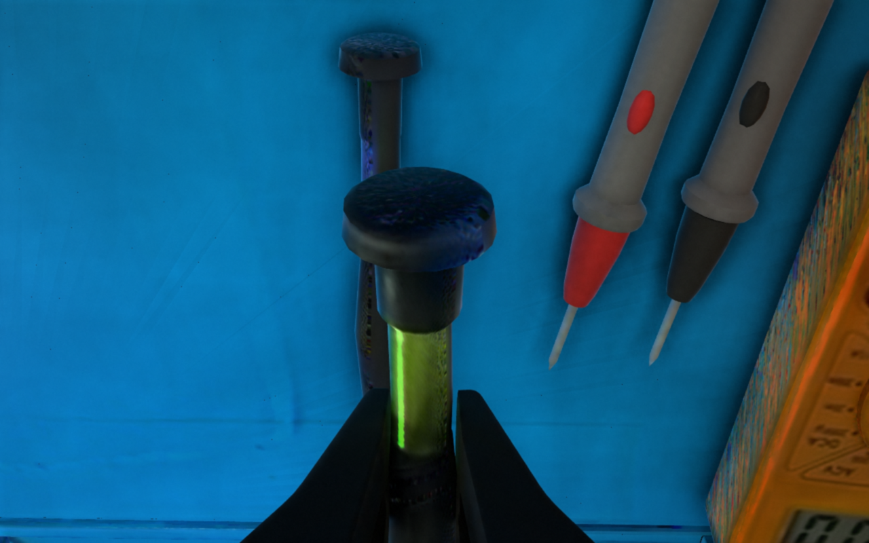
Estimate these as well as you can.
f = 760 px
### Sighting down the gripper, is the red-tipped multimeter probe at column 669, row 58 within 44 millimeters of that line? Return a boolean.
false

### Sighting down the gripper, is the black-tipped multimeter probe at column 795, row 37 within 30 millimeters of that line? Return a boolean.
false

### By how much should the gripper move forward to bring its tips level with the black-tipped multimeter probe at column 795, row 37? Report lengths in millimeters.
37 millimeters

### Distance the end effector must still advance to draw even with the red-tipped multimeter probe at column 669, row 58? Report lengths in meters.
0.037 meters

